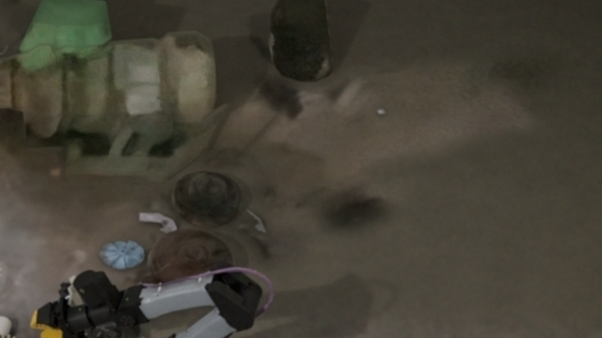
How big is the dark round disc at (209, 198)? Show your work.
Physical span ≈ 18.4 cm
Edge pixels: (172, 198), (242, 198)
Apparent span = 242 - 172 = 70 px
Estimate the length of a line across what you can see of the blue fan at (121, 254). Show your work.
Physical span ≈ 11.1 cm
Edge pixels: (100, 256), (143, 253)
Apparent span = √((143 - 100)² + (256 - 253)²) = 43 px
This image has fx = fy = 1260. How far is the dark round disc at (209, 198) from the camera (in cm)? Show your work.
Distance = focal length · physical span / apparent span = 1260 · 18.4 / 70 = 331.2 cm
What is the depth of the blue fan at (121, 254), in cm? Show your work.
Distance = focal length · physical span / apparent span = 1260 · 11.1 / 43 = 325.3 cm
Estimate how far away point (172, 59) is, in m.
3.403
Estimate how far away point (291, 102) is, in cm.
369.5
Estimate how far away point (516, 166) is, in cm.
355.4
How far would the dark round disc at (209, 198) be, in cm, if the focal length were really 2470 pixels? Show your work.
Distance = focal length · physical span / apparent span = 2470 · 18.4 / 70 = 649.3 cm
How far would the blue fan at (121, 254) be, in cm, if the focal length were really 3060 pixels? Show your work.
Distance = focal length · physical span / apparent span = 3060 · 11.1 / 43 = 789.9 cm
